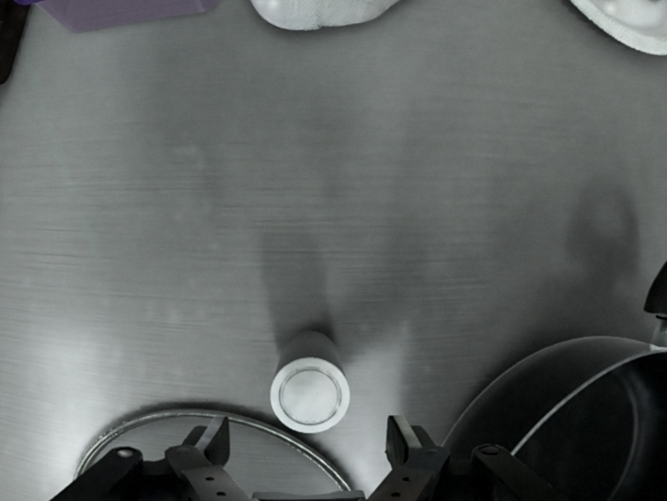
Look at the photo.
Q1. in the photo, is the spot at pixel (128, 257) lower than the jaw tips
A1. No.

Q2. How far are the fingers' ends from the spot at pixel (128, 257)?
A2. 0.191 metres in a straight line.

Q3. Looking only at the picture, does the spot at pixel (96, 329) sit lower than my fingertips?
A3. No.

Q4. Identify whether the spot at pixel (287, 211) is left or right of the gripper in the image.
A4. From what I can see, left.

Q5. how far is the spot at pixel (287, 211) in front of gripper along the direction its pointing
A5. Estimated 0.119 metres.

